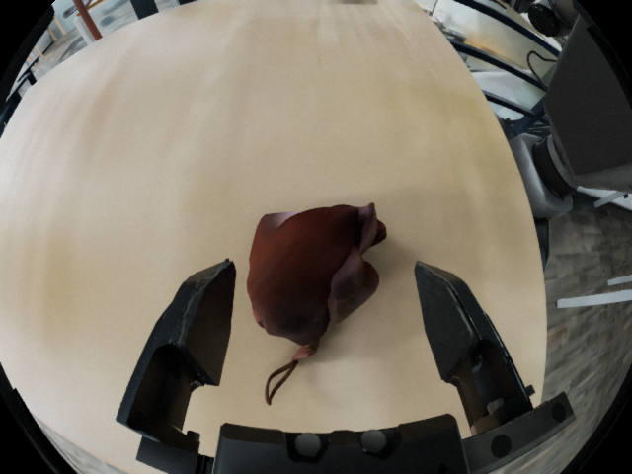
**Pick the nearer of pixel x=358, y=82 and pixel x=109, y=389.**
Pixel x=109, y=389.

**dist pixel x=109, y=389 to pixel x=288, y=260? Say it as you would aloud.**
Two hundred twenty-seven millimetres.

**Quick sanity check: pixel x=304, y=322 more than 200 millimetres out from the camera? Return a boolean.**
False

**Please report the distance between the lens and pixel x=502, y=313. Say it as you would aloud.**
One hundred seventy-four millimetres.

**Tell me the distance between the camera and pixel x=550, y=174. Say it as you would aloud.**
Two hundred twelve millimetres.

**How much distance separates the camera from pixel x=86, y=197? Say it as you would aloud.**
One hundred eighty-three millimetres.

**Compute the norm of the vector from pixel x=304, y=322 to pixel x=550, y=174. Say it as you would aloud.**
Three hundred sixty-two millimetres.

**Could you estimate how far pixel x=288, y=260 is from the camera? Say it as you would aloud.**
One hundred sixteen millimetres.

